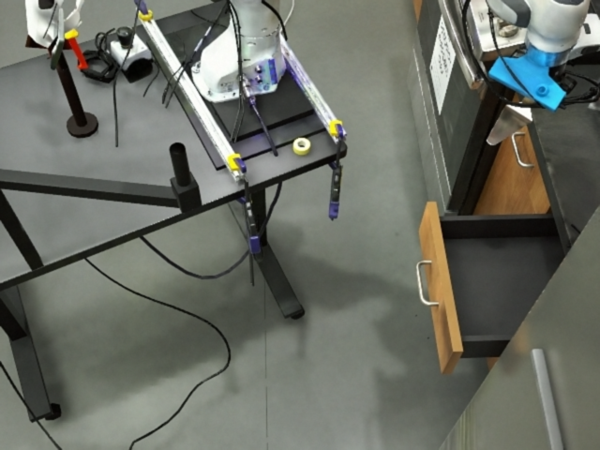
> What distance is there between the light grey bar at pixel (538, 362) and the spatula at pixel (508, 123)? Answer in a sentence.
As the crow flies, the light grey bar at pixel (538, 362) to the spatula at pixel (508, 123) is 0.53 m.
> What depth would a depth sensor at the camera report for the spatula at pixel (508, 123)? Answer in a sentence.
In camera coordinates, the spatula at pixel (508, 123) has a depth of 1.34 m.
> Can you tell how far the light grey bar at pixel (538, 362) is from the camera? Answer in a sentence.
From the lens, the light grey bar at pixel (538, 362) is about 0.99 m away.
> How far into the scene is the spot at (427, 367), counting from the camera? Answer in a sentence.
In this image, the depth of the spot at (427, 367) is roughly 2.13 m.
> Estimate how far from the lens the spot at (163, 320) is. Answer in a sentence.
Seen from the camera, the spot at (163, 320) lies at a depth of 2.20 m.
